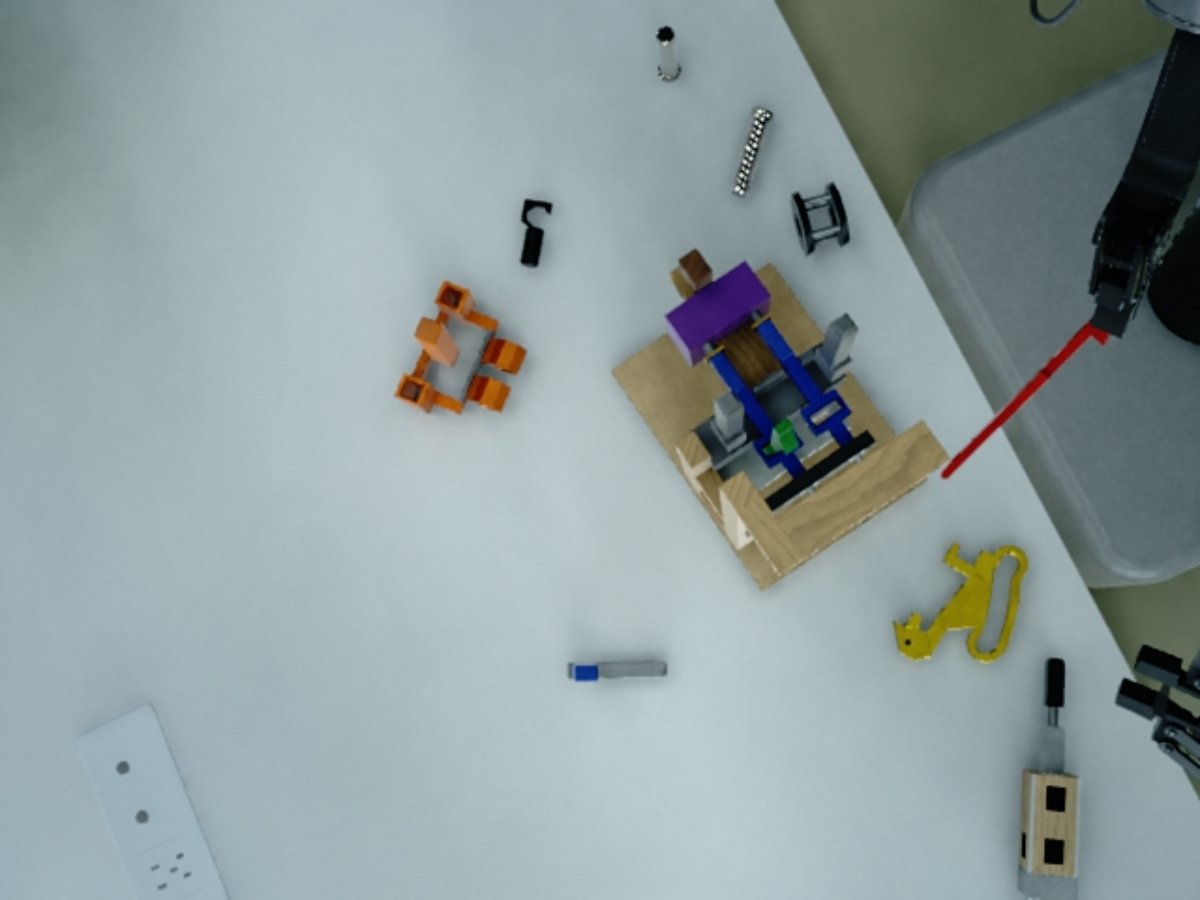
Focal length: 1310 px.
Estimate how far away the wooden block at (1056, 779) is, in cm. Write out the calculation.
True span ≈ 3.4 cm
Edge pixels: (1022, 778), (1081, 780)
Apparent span = √((1081 − 1022)² + (780 − 778)²) = 59 px
Depth = focal length × true span ÷ apparent span = 1310 × 3.4 ÷ 59 = 75.5 cm
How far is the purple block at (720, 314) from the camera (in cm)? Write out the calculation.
True span ≈ 5.7 cm
Edge pixels: (676, 344), (764, 286)
Apparent span = √((764 − 676)² + (344 − 286)²) = 105 px
Depth = focal length × true span ÷ apparent span = 1310 × 5.7 ÷ 105 = 71.1 cm
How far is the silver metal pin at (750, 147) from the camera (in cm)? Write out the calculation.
True span ≈ 5.9 cm
Edge pixels: (735, 194), (764, 108)
Apparent span = √((764 − 735)² + (194 − 108)²) = 91 px
Depth = focal length × true span ÷ apparent span = 1310 × 5.9 ÷ 91 = 84.9 cm
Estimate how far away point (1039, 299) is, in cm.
131.0
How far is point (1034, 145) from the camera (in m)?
1.331
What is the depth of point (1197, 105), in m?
0.493
